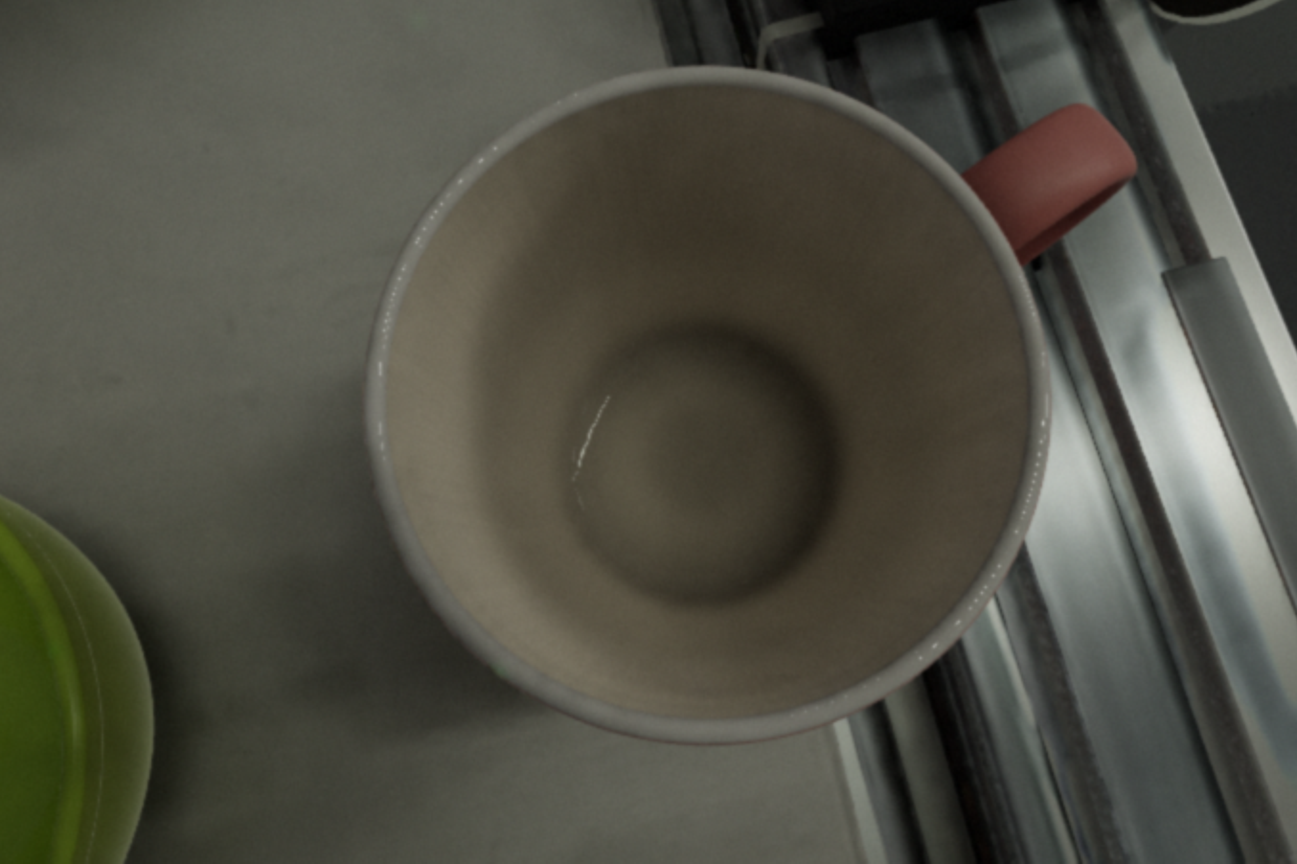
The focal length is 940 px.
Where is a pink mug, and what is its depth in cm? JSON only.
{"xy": [640, 315], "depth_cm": 20.0}
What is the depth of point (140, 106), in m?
0.235
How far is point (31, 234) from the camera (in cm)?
22.6
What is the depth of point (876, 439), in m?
0.183
